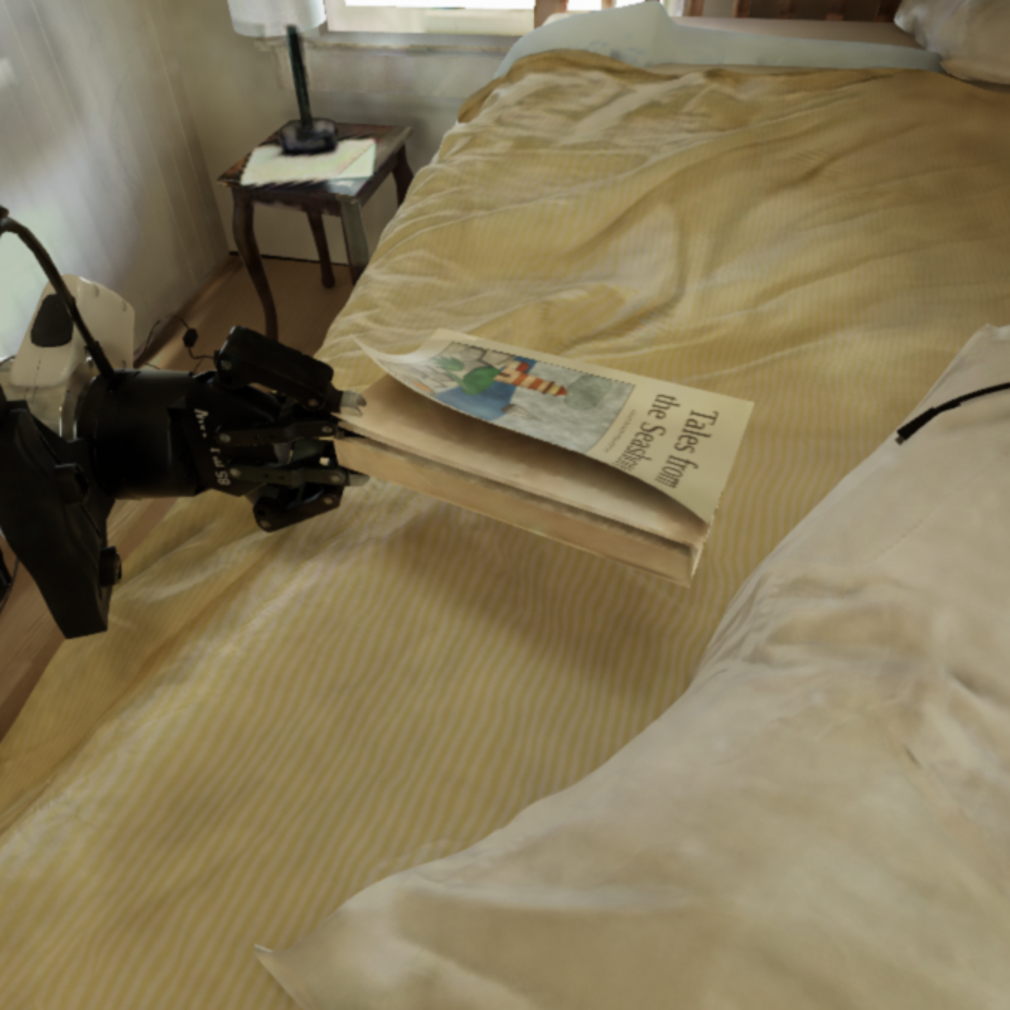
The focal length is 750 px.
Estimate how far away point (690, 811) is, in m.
0.30
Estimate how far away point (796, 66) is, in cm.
134.9
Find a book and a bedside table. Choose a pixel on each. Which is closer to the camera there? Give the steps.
Book: pixel (484, 439), depth ≈ 39.7 cm
Bedside table: pixel (326, 192), depth ≈ 170.7 cm
Depths: 39.7 < 170.7
Answer: book
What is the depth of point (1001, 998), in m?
0.23
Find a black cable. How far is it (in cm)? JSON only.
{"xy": [910, 427], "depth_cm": 48.0}
